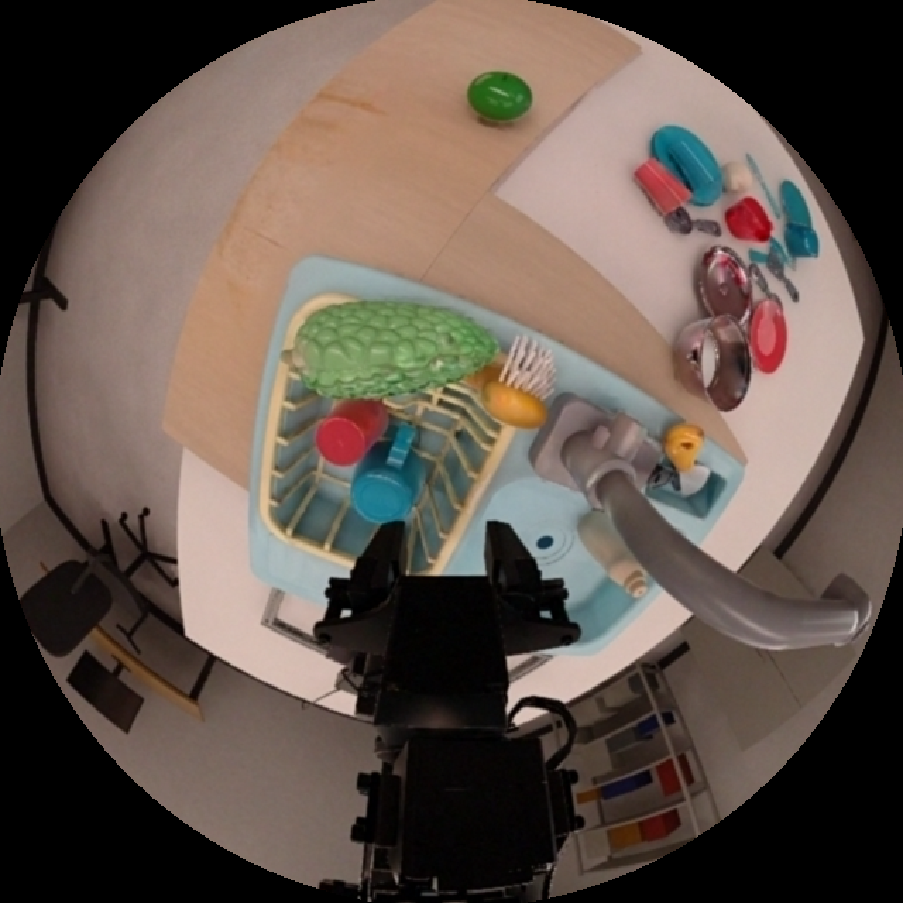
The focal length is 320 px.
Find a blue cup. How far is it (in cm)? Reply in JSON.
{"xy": [381, 491], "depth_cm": 21.0}
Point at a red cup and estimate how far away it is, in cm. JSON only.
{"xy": [357, 432], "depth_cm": 18.0}
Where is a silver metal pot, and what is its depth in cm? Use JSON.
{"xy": [711, 366], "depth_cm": 27.0}
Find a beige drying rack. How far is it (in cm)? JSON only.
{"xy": [491, 463], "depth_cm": 18.3}
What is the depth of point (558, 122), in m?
0.175
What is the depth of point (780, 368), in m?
0.269
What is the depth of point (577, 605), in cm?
33.0
